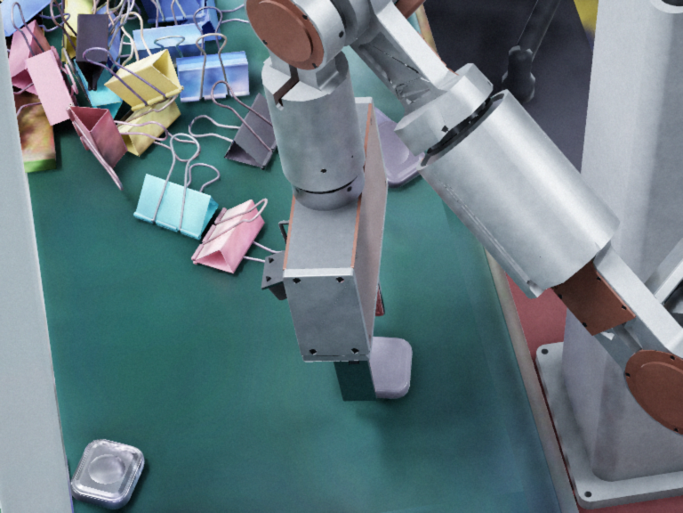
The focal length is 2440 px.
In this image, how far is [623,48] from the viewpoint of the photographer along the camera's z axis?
71.02 inches

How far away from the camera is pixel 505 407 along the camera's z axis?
5.395 feet

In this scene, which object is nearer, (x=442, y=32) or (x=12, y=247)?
(x=12, y=247)

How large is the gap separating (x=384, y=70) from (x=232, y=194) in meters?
0.338

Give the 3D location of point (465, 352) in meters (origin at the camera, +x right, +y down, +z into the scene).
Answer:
(0.085, 0.066, 1.676)

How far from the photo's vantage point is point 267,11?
1412 mm

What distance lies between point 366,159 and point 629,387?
0.217m

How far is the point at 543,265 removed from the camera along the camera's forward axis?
1436mm

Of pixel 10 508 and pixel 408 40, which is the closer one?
pixel 408 40

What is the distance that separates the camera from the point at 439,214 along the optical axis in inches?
69.27

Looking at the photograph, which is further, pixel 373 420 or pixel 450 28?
pixel 450 28

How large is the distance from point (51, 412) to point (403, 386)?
285 mm

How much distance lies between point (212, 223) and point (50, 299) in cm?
13.1

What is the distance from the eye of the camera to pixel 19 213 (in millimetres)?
1323

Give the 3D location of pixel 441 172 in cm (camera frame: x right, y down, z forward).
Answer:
(5.9, -4.9, 143.2)

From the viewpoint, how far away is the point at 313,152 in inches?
57.73

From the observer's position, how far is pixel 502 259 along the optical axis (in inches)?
57.12
